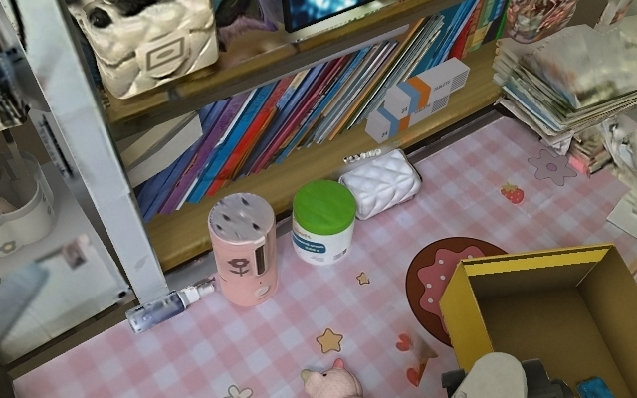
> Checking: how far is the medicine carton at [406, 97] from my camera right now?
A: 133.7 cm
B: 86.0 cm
B
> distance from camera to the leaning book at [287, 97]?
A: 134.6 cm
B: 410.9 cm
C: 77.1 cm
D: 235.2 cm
C
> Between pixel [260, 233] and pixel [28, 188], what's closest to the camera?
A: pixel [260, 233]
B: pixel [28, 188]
A
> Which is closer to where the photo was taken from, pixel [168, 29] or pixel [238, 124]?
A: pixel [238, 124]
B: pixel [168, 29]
B
